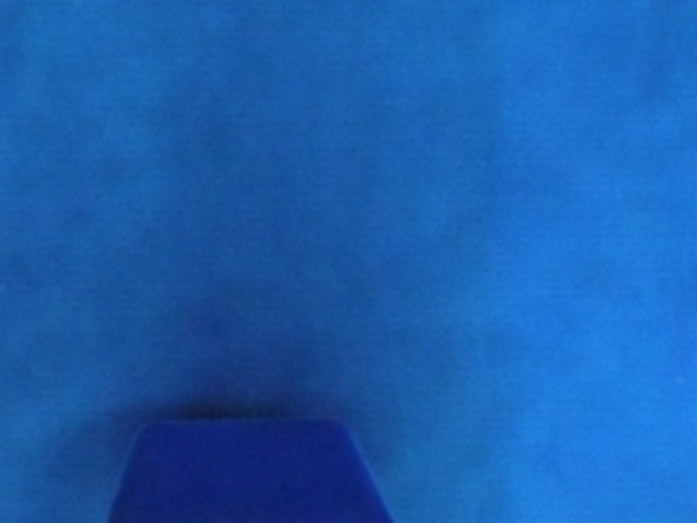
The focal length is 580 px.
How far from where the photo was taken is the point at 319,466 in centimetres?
10.7

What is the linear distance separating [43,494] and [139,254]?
6.1cm

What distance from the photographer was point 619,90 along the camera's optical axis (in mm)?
148

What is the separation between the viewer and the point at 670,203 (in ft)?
0.508

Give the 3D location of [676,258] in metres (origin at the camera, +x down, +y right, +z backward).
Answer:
(-0.003, 0.075, -0.157)

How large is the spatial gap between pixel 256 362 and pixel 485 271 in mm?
58

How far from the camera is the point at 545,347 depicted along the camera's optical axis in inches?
6.07

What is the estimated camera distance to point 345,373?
0.146 metres

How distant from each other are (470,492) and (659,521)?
46 millimetres

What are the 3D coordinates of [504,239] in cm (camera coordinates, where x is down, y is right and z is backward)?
(-0.7, 3.5, -14.8)

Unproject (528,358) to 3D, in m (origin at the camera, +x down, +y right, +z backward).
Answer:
(0.021, 0.040, -0.154)

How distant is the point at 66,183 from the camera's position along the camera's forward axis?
0.126 m

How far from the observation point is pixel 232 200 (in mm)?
135

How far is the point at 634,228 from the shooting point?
0.154 meters

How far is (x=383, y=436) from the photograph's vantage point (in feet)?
0.492
